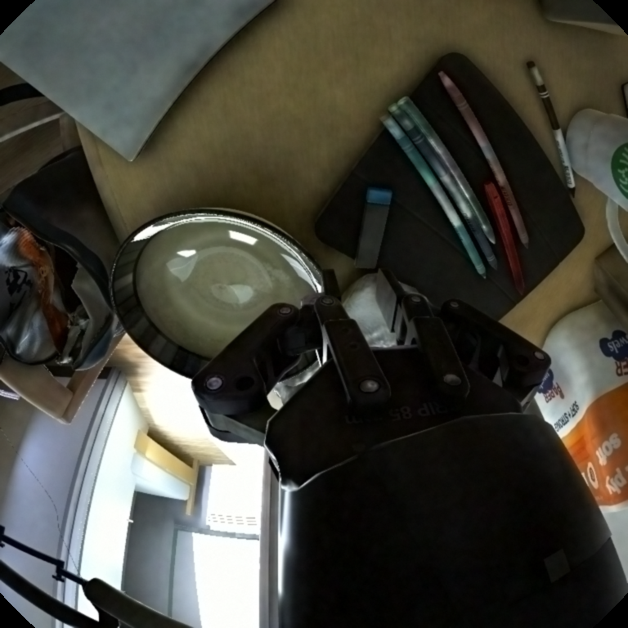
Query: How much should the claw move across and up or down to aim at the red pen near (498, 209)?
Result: That's 13.2 cm to the right and 4.5 cm up.
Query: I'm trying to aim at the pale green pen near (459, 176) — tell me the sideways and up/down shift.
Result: 8.6 cm to the right and 6.7 cm up should do it.
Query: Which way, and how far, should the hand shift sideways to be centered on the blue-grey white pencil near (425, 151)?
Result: From here, 5.6 cm to the right.
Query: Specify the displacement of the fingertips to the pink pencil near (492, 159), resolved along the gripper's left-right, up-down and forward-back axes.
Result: 11.4 cm to the right, 8.6 cm up and 4.8 cm forward from the fingertips.
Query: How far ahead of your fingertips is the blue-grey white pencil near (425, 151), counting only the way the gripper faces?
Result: 5.0 cm along the approach axis.
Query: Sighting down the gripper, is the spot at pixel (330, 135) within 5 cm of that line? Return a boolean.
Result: False
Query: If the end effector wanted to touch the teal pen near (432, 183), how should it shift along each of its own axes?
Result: The teal pen near (432, 183) is 6.5 cm to the right, 5.8 cm up and 5.4 cm forward.
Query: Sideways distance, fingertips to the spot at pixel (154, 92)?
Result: Just about 13.2 cm to the left.
